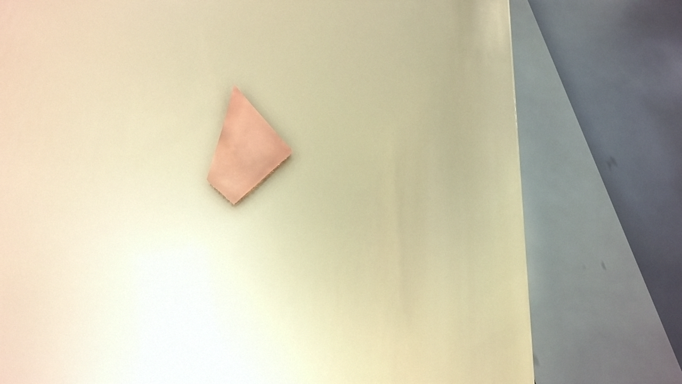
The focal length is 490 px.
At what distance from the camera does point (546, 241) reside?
1.56 m

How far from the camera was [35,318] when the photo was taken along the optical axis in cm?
11.4

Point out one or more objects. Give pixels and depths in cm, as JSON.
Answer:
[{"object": "peach paper scrap", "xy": [242, 148], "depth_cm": 14.0}]

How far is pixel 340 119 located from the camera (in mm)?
152

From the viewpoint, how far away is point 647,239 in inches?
65.21

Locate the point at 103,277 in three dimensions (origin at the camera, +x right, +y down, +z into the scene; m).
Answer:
(-0.058, 0.021, 0.120)

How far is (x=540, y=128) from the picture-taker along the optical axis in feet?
5.70

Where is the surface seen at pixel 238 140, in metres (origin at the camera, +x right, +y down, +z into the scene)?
(-0.029, -0.015, 0.141)

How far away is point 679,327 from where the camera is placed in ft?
5.09

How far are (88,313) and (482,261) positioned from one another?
10.5 centimetres

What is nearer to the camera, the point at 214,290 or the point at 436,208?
the point at 214,290

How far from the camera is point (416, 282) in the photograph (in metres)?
0.14

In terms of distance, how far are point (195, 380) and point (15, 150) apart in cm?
7.5

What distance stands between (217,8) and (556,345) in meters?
1.53

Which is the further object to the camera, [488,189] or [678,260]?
[678,260]

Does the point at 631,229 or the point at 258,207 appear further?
the point at 631,229

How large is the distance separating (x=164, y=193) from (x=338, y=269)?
0.166ft

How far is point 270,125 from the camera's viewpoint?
146mm
